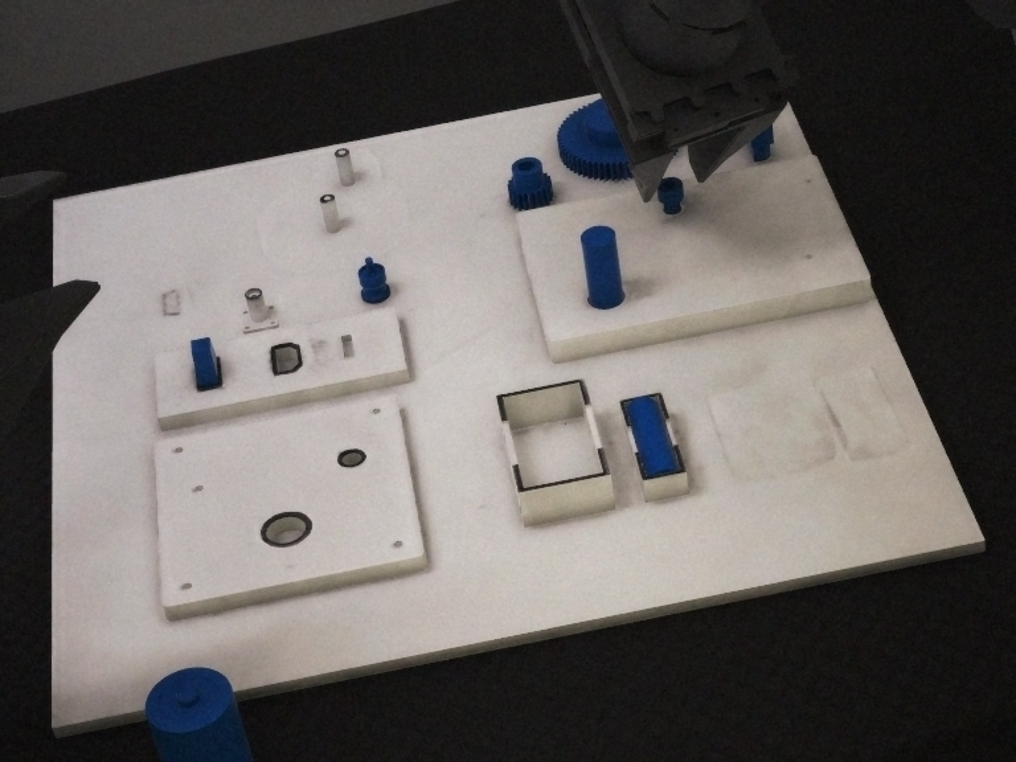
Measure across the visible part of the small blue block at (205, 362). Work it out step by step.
Physical size: about 2.2 cm
Edges: (200, 338), (210, 386)
Size in the image = sqrt((210 - 200)^2 + (386 - 338)^2) = 49 px
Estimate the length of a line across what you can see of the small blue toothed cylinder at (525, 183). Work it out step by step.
Physical size: about 2.1 cm
Edges: (508, 186), (550, 179)
Size in the image = sqrt((550 - 508)^2 + (186 - 179)^2) = 43 px
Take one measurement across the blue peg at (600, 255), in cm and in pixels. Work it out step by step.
Physical size: about 4.0 cm
Edges: (596, 226), (608, 309)
Size in the image = sqrt((608 - 596)^2 + (309 - 226)^2) = 84 px
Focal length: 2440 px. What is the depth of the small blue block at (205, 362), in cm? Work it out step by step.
Distance = focal length * physical size / size in the image = 2440 * 2.2 / 49 = 109.6 cm
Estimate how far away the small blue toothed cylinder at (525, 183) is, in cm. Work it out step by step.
Distance = focal length * physical size / size in the image = 2440 * 2.1 / 43 = 119.2 cm
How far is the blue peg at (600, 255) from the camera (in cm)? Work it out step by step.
Distance = focal length * physical size / size in the image = 2440 * 4.0 / 84 = 116.2 cm
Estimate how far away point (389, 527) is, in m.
1.031
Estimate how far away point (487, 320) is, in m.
1.147
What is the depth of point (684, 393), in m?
1.087
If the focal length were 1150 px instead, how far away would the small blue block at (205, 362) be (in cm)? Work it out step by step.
Distance = focal length * physical size / size in the image = 1150 * 2.2 / 49 = 51.6 cm
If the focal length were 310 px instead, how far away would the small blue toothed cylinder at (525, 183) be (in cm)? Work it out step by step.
Distance = focal length * physical size / size in the image = 310 * 2.1 / 43 = 15.1 cm
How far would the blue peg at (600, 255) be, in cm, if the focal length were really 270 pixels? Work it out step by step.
Distance = focal length * physical size / size in the image = 270 * 4.0 / 84 = 12.9 cm
